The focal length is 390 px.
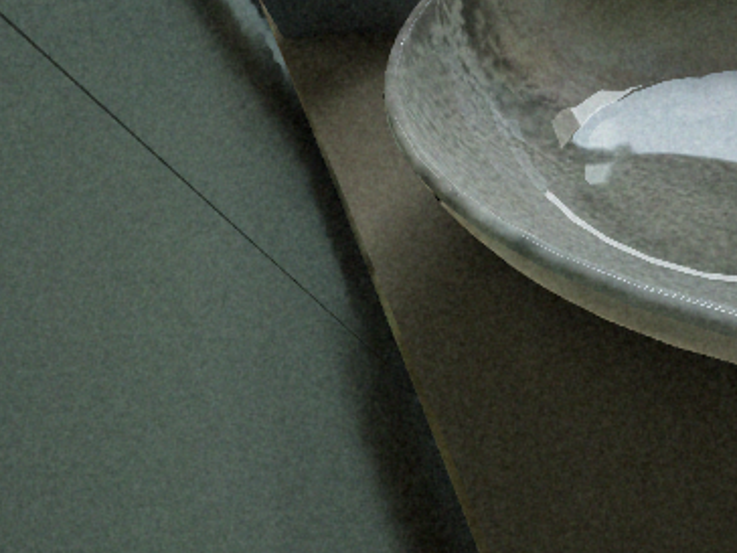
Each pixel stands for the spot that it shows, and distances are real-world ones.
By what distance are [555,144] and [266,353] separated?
0.298 ft

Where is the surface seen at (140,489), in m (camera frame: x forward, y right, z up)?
(0.037, -0.017, -0.017)

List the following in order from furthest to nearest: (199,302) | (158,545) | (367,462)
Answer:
(367,462) > (199,302) > (158,545)

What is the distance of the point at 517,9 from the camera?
10.2 cm

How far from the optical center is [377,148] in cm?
15.1

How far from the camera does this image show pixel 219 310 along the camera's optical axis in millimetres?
61

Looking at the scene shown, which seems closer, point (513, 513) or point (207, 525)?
point (207, 525)

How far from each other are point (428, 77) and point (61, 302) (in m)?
0.08

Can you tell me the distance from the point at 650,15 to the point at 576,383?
113 millimetres

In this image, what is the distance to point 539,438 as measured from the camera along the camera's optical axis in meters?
0.08

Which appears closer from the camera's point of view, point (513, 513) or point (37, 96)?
point (37, 96)

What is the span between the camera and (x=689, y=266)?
6.8 centimetres

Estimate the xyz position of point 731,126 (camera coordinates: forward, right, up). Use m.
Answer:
(0.082, 0.096, 0.039)

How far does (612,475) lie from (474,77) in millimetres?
98

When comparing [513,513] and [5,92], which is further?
[513,513]

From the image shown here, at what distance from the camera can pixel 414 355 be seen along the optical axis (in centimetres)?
9.9

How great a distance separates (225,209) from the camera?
0.08 meters

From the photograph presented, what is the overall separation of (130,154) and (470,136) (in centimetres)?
6.9

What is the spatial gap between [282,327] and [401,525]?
44mm

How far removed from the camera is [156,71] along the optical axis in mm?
88

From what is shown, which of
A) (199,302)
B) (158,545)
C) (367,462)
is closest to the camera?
(158,545)

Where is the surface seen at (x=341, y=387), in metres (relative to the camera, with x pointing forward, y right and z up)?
(0.087, -0.003, -0.023)

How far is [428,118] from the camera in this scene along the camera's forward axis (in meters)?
0.08
